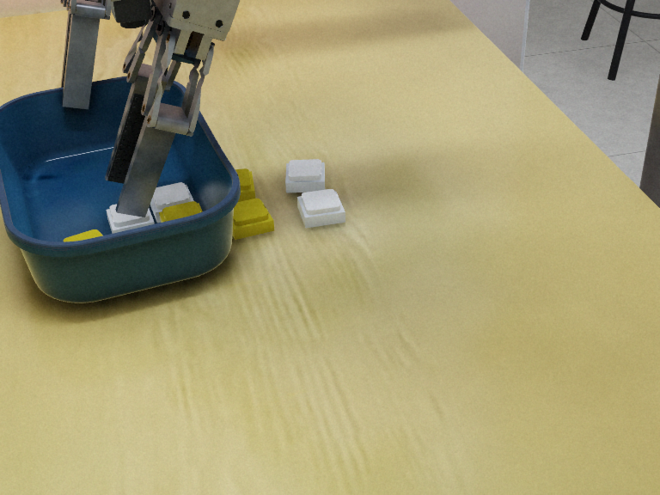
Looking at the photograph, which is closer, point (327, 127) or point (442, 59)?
point (327, 127)

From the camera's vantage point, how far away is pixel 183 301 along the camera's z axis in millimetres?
654

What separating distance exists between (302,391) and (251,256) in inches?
5.84

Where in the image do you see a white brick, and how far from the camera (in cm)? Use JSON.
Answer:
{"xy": [314, 210], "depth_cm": 71.9}

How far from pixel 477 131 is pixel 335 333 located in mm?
300

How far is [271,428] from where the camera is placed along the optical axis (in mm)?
553

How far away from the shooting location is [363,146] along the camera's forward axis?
827mm

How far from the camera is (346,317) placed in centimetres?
63.5

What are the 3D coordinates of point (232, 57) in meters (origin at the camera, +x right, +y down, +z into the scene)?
(-0.101, -0.198, 0.991)

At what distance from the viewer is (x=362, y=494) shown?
0.511 m

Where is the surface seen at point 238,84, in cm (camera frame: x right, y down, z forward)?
(-9.0, -16.0, 93.6)

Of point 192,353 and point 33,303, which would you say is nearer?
point 192,353

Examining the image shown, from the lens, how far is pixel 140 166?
67.1 cm

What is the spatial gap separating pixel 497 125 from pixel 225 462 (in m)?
0.444

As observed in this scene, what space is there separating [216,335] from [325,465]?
0.441 feet

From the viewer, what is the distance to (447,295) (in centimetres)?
65.2

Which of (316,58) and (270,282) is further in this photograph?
(316,58)

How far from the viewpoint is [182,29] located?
61.6 centimetres
